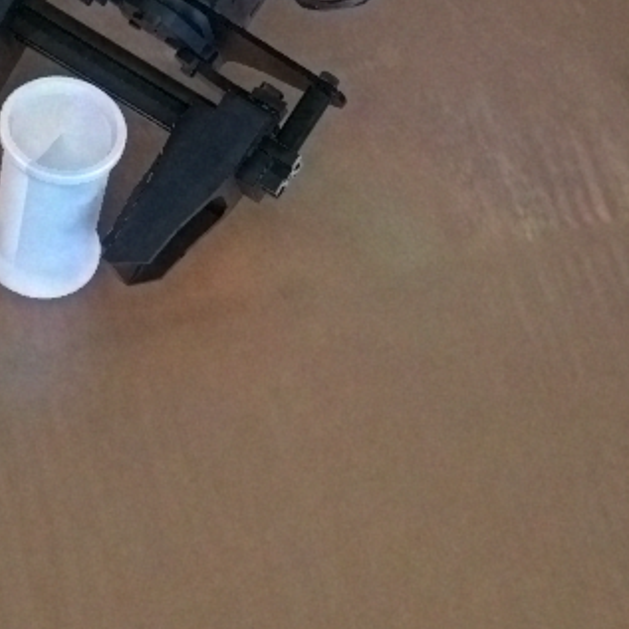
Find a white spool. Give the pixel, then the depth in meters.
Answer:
[50,122], 0.492 meters

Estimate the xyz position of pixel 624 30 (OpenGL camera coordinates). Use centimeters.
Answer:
(8.5, 7.8, -61.0)

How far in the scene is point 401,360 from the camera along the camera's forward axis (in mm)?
535

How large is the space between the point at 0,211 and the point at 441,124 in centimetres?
13.1

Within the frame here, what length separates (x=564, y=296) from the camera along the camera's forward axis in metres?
0.556

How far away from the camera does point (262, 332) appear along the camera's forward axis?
0.531 meters

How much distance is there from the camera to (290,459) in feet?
1.682

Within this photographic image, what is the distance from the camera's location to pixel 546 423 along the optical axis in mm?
534

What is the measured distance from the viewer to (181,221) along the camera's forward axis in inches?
19.32

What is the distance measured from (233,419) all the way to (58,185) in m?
0.073

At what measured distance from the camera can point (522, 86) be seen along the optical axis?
1.940 ft

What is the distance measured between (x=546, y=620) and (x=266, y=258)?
11.4cm

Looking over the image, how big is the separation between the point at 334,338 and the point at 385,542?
5.6 cm

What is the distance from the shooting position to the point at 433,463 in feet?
1.708

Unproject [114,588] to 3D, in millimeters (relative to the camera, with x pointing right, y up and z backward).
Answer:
(-45, -62, -485)
